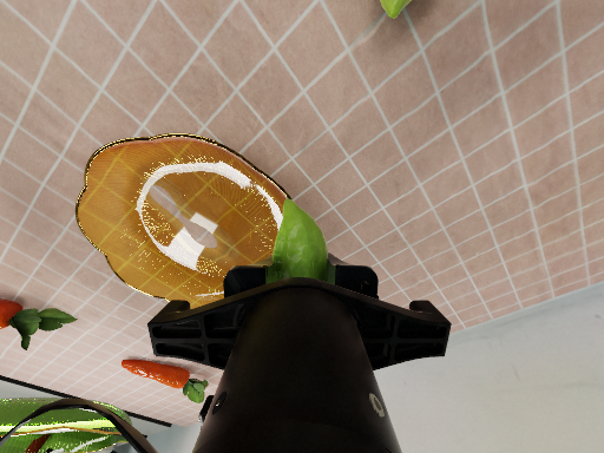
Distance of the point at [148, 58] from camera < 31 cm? yes
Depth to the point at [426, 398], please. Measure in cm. roughly 38.1 cm
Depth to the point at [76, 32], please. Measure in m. roughly 0.171 m
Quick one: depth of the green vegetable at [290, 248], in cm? roughly 14.0 cm
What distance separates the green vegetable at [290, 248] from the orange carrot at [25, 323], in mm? roughly 510 mm
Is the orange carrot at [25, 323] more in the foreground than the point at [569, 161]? no
